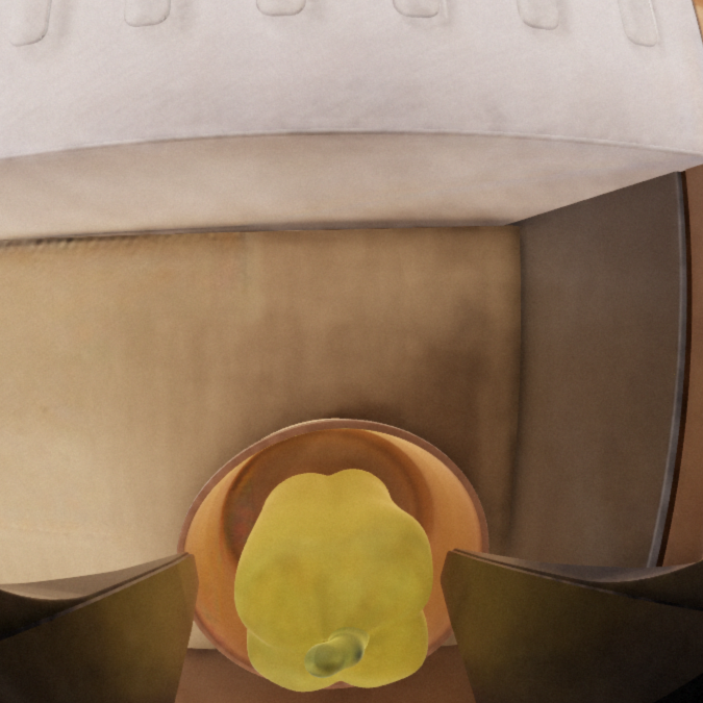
- Looking at this photo, what's the depth of the spot at pixel (54,339)? Use centimetres.
- 15.4 cm from the camera.
- What's the camera's distance to the spot at pixel (655,600)? Use centimetres.
- It's roughly 5.0 cm from the lens.
- I'm checking: the spot at pixel (329,529) further than 30 cm from the camera? (yes/no)
- No.
